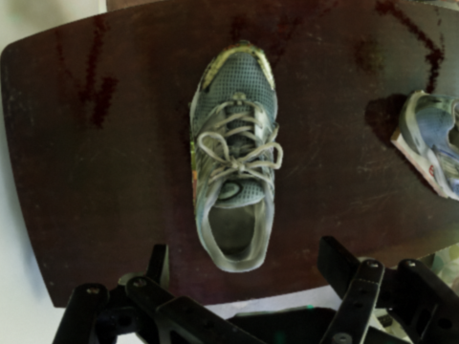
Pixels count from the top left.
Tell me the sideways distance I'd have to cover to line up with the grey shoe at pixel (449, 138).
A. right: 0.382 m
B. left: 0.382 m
A
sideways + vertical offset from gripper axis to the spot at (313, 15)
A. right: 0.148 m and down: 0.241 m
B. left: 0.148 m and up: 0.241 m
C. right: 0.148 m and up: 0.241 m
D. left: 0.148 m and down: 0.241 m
C
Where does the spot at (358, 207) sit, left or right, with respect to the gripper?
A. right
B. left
A
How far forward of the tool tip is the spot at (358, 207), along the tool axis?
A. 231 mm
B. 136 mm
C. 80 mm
A
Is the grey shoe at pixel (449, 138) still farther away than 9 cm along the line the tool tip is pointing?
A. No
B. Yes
B
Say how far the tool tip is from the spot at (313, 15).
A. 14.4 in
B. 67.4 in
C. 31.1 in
A
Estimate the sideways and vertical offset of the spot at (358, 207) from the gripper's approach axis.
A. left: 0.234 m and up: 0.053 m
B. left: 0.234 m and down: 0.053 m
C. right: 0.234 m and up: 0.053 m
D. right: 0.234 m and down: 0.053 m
D
